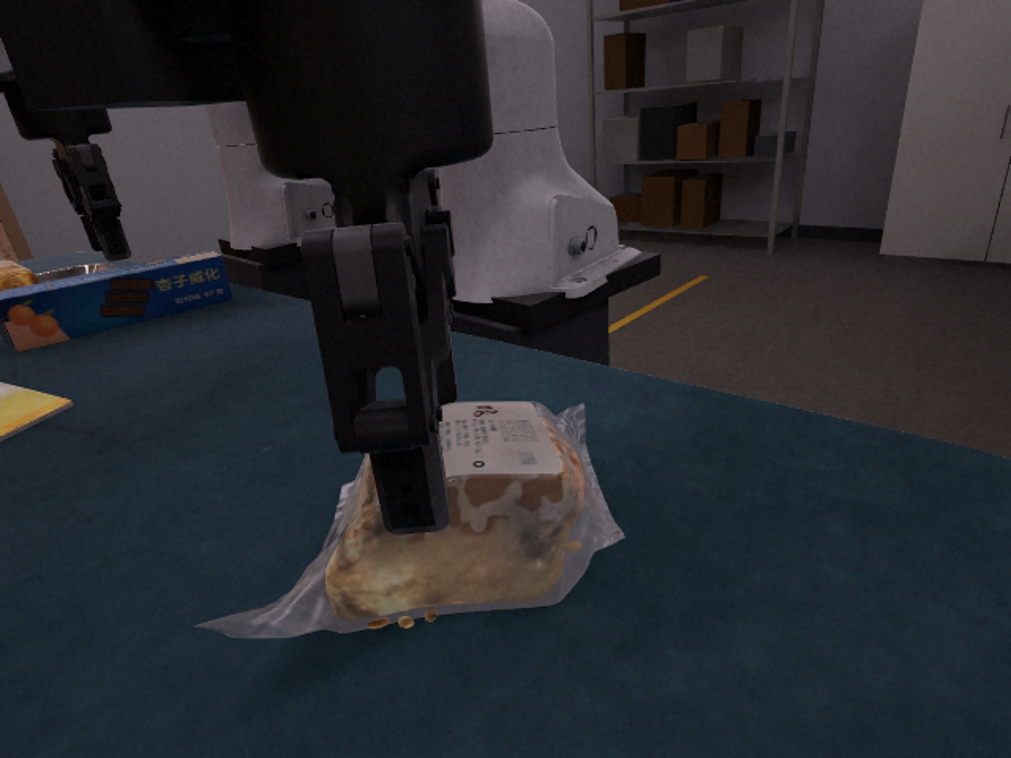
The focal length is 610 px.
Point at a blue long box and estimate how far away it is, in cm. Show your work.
Pixel: (165, 278)
Edges: (106, 270), (119, 328)
Apparent size = sqrt((119 - 106)^2 + (328 - 270)^2) = 59 px
Real size ≈ 6.2 cm
Distance = focal length * real size / apparent size = 610 * 6.2 / 59 = 64.1 cm
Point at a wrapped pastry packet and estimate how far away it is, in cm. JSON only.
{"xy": [507, 507], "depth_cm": 22.1}
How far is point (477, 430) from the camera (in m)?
0.245
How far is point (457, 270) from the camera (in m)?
0.555
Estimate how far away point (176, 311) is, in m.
0.651
